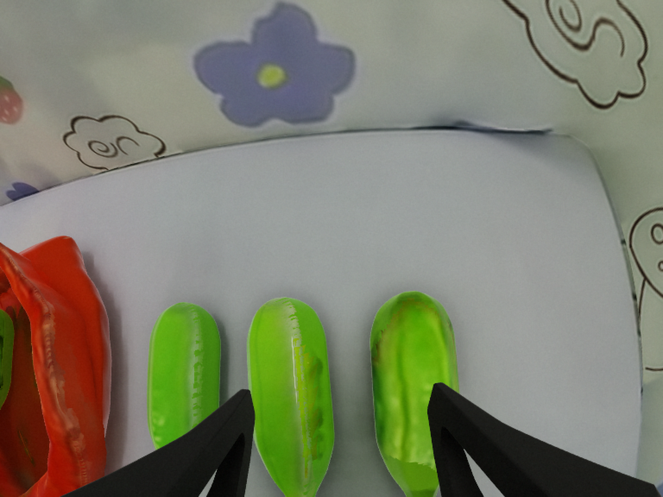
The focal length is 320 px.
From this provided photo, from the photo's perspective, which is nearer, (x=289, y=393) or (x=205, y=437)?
(x=205, y=437)

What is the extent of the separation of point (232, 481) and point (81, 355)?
0.550 feet

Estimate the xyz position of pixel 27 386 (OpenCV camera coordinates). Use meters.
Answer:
(-0.327, 0.149, 0.203)

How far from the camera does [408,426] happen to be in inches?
5.20

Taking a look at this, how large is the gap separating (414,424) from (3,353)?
40.6 cm

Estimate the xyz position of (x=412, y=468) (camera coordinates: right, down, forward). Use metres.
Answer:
(0.040, 0.109, 0.127)

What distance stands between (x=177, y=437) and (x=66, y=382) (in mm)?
83

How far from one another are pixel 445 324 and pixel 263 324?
0.095 meters

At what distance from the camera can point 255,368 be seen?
0.498 ft

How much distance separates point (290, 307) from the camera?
166mm

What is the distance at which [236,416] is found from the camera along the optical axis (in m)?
0.077

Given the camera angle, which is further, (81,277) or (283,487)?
(81,277)

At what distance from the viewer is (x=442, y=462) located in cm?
7.6

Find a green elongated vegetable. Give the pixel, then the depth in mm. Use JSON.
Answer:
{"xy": [306, 438], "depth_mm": 137}

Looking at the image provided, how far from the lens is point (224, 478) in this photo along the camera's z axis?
0.073 meters

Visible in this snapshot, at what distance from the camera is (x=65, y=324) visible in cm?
15.5

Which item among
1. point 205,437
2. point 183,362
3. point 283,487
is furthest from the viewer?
point 183,362

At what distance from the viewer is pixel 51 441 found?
0.116 m
